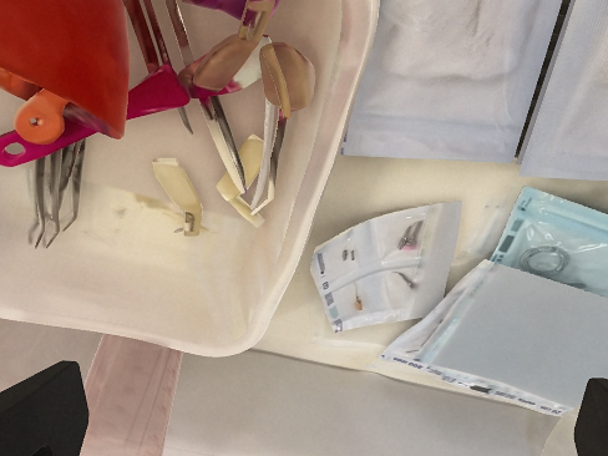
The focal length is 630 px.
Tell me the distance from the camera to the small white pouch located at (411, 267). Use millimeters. 446
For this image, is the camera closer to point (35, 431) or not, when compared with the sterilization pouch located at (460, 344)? Yep.
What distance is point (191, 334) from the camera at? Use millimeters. 423
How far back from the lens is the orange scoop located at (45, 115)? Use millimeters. 329
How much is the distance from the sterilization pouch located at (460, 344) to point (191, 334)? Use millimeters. 213
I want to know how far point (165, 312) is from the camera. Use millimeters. 428
